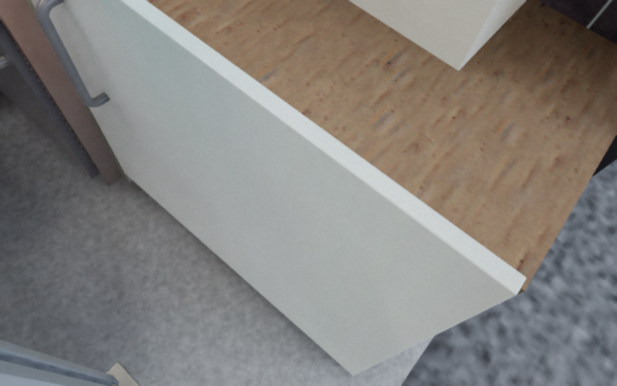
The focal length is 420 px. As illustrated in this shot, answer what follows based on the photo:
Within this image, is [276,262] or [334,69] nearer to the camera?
[334,69]

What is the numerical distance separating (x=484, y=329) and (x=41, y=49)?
0.689m

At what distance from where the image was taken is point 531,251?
218 millimetres

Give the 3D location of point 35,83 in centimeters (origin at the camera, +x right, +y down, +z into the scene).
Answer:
(-31.3, -12.5, 48.4)

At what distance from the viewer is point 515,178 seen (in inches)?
9.42

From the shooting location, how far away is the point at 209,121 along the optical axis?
1.018 ft

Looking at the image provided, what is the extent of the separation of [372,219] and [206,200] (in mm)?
258

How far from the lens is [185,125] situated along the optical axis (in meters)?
0.350

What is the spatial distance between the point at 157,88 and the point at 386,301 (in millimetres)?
243

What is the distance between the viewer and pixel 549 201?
0.234 m

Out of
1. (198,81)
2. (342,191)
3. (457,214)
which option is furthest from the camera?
(198,81)

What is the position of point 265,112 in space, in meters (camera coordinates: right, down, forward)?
(-0.025, -0.047, 0.248)

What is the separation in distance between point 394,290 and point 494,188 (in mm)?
103

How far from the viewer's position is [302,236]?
0.344m

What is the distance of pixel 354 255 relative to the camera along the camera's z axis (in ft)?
0.986

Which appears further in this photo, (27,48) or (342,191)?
(27,48)

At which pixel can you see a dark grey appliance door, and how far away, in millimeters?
(20, 79), 490 millimeters

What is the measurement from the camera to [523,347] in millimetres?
638
